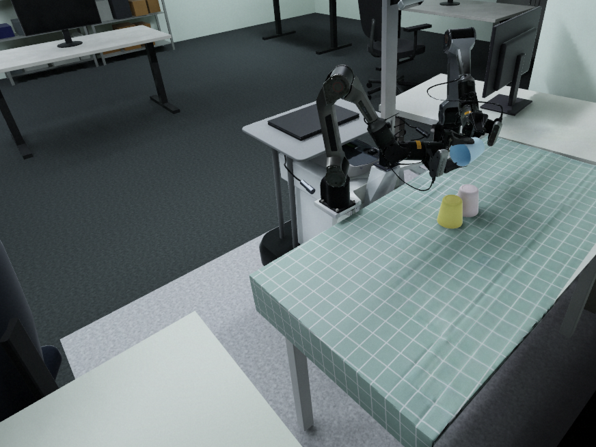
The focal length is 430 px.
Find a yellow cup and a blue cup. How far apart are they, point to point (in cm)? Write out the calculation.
Yellow cup: pixel (453, 214), depth ≈ 126.9 cm
Blue cup: pixel (458, 154), depth ≈ 129.3 cm
Gap across the image ≈ 17.9 cm
Depth gap = 129.3 - 126.9 = 2.4 cm
Straight-line distance = sqrt(gap across the image^2 + depth gap^2) = sqrt(17.9^2 + 2.4^2) = 18.1 cm
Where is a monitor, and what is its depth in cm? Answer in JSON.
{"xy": [510, 43], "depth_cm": 180.9}
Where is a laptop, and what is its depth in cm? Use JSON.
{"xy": [309, 121], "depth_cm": 178.3}
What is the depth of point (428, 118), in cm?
199.6
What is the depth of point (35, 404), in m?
0.881
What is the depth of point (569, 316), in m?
1.749
